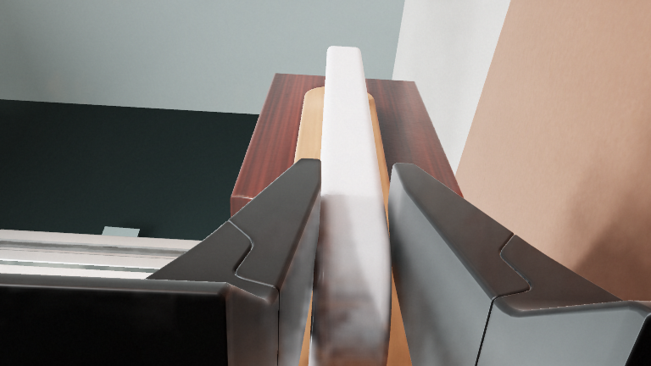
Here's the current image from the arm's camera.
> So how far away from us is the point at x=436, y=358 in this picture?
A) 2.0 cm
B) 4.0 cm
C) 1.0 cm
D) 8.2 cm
D)
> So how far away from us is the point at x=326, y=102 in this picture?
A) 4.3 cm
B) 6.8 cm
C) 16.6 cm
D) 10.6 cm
C)
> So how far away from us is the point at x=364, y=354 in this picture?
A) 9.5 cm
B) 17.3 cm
A)
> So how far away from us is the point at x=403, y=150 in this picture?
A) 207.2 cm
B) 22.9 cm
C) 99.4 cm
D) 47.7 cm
B)
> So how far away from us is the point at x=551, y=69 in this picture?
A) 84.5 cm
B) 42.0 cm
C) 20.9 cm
B)
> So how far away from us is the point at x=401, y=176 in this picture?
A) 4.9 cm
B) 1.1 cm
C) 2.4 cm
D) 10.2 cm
D)
